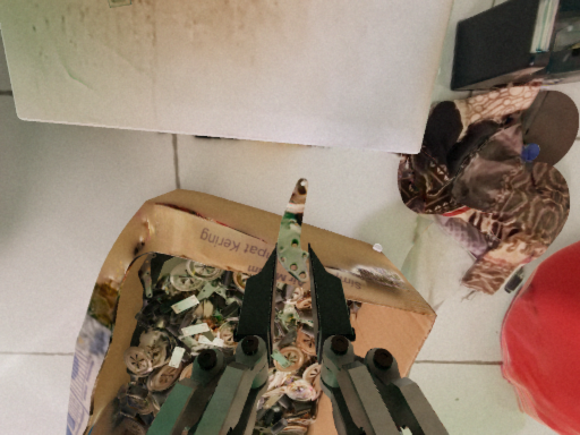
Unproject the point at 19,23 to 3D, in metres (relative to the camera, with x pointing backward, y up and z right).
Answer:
(-0.132, 0.098, -0.136)

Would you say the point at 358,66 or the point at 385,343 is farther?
the point at 385,343

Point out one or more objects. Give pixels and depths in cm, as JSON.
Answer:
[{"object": "cardboard box", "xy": [239, 232], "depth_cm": 19.9}, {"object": "flat tapered bracket", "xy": [293, 206], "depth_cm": 13.4}]

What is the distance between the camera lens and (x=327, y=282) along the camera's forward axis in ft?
0.362

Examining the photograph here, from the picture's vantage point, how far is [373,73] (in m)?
0.149

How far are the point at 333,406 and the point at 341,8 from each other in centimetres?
18.3

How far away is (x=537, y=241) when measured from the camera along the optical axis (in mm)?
258

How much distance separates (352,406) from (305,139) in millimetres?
131

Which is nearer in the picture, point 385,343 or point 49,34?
point 49,34

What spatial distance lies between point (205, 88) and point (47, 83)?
8.3cm

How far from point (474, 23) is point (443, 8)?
0.129m

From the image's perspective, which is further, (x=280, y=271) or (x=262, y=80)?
(x=280, y=271)

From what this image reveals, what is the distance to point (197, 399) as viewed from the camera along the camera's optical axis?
0.071m

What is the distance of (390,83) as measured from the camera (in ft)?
0.496

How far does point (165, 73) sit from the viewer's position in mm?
143

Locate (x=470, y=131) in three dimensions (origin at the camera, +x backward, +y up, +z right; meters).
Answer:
(-0.245, 0.080, 0.168)

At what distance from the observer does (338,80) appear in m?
0.149

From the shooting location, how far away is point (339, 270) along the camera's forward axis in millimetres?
198
